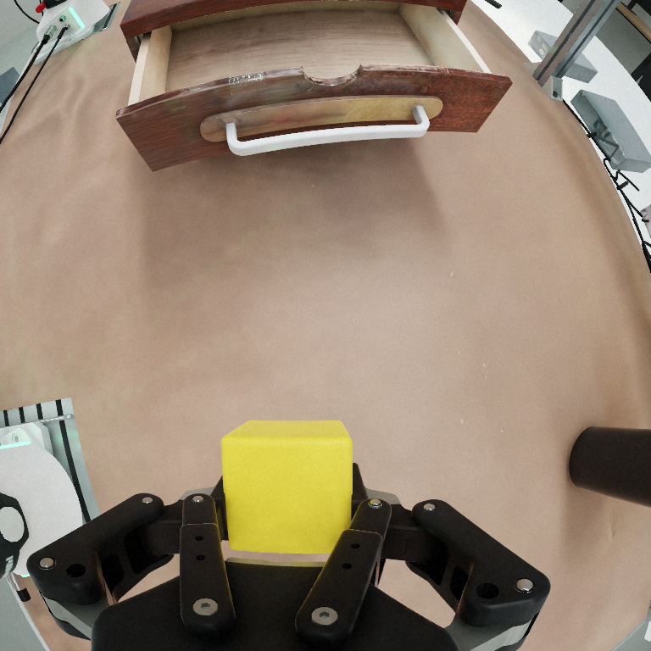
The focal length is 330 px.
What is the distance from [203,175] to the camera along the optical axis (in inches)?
14.61

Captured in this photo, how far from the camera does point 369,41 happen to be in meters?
0.290

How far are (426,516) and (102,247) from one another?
434 mm

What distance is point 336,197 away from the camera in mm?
375

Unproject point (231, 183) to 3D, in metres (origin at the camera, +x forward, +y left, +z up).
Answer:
(0.371, 0.114, 0.173)

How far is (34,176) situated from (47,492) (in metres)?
0.477

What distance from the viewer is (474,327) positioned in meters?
0.357

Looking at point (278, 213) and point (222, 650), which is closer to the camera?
point (222, 650)

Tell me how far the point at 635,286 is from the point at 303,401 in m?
0.572

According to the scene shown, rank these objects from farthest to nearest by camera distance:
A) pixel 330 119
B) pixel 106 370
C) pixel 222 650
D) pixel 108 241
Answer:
1. pixel 108 241
2. pixel 106 370
3. pixel 330 119
4. pixel 222 650

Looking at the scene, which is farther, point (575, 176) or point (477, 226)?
point (575, 176)

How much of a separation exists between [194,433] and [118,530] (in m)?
0.256

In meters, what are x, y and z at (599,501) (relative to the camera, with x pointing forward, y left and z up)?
(0.325, -0.405, -0.260)

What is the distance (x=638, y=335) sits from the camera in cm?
37.7

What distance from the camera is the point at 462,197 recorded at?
389 mm

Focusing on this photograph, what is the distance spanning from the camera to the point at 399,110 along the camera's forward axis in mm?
239

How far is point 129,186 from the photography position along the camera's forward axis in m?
0.363

